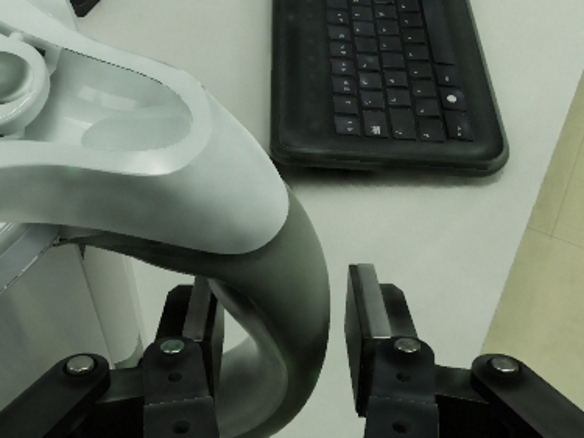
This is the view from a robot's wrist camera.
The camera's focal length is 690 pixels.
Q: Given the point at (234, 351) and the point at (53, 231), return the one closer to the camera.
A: the point at (53, 231)
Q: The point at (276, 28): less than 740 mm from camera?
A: yes
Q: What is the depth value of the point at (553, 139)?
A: 477 mm
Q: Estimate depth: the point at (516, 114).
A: 492 mm
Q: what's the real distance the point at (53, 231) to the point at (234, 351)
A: 93 mm
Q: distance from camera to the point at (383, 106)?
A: 461 mm
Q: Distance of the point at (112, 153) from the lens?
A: 121 mm
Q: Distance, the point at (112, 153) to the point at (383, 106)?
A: 358 mm
